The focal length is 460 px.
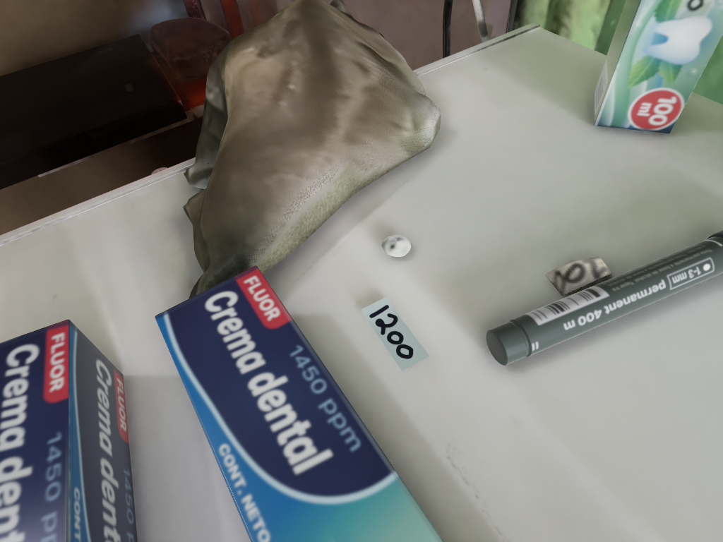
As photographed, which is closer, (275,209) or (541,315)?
(541,315)

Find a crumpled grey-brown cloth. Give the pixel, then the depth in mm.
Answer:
[347, 92], 218 mm

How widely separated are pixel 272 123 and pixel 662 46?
0.192 m

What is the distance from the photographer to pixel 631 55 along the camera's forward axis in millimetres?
231

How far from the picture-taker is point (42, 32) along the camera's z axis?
1259 millimetres

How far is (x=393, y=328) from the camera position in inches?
7.34

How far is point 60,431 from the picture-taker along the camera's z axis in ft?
0.416

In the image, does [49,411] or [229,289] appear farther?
[229,289]

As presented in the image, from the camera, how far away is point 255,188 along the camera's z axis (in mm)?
193

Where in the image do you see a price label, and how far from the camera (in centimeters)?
(386, 319), 19.0 centimeters

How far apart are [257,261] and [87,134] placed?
2.662 feet

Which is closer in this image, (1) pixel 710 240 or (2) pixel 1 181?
(1) pixel 710 240

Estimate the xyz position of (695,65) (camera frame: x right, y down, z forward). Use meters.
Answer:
(0.164, -0.101, 0.226)

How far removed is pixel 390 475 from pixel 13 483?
97mm

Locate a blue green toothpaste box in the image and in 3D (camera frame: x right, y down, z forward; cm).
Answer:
[264, 395], at (-2.9, 3.7, 13.7)

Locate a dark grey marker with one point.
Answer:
[551, 329]

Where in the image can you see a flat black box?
(119, 83)

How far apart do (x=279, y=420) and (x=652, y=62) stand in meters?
0.245

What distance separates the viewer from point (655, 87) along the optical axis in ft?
0.784

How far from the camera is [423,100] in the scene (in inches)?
9.90

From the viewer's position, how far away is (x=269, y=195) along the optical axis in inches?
7.66

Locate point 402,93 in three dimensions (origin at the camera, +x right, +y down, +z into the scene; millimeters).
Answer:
(21, -94, 243)
